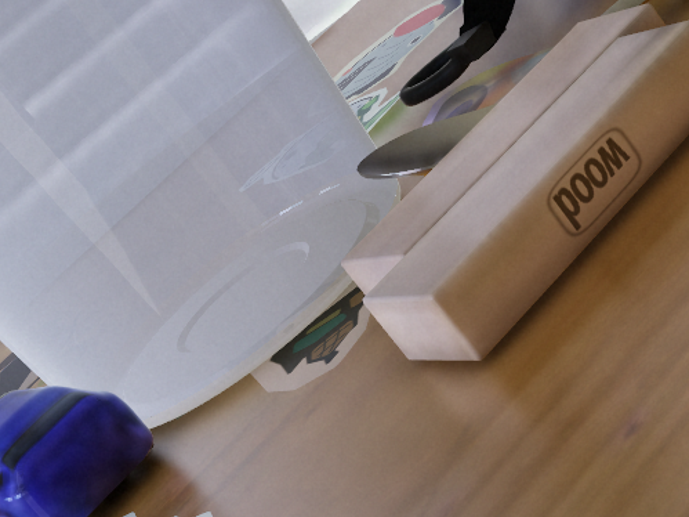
(1) From the blue toy car @ (17, 481), how far is pixel (258, 492) in centimetres? Return JSON.
Solution: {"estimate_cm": 5.8}
(2) How far does the camera sit from the wooden block @ (623, 127) in centimetres? Return JSON.
Solution: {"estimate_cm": 30.9}
(3) Can you measure pixel (609, 481) to the wooden block @ (623, 127) in centimetres? Return JSON.
Solution: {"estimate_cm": 9.1}
(4) At what distance from the camera does pixel (177, 445) appear in centimetres? Return JSON.
Solution: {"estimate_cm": 36.3}
(5) Estimate the distance from the camera to pixel (543, 459). Give it in centimetres. Return JSON.
Solution: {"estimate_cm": 25.3}
(6) Find the distance between pixel (609, 481) and the camera. Give it in centimetres. Return JSON.
Solution: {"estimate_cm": 23.6}
(7) Which is the closer of the two, the blue toy car @ (17, 481) or pixel (626, 237)? Return JSON.
Solution: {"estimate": "pixel (626, 237)"}
